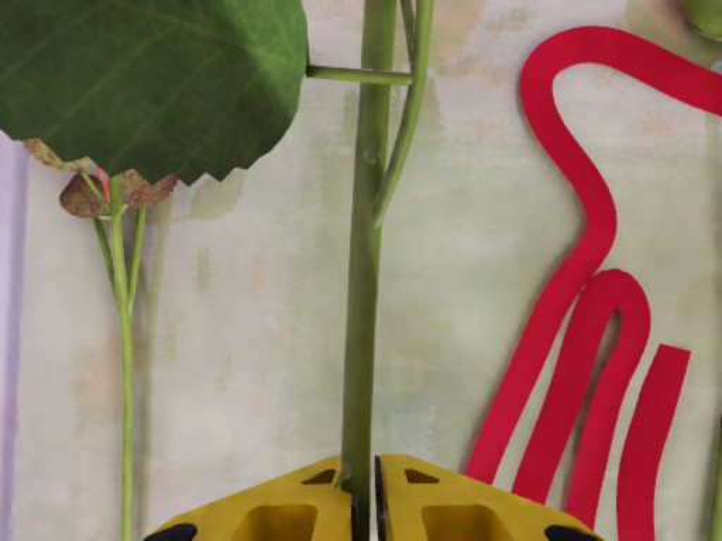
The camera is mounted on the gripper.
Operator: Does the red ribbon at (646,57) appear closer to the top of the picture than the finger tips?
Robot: Yes.
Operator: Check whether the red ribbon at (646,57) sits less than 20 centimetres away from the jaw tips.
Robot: Yes.
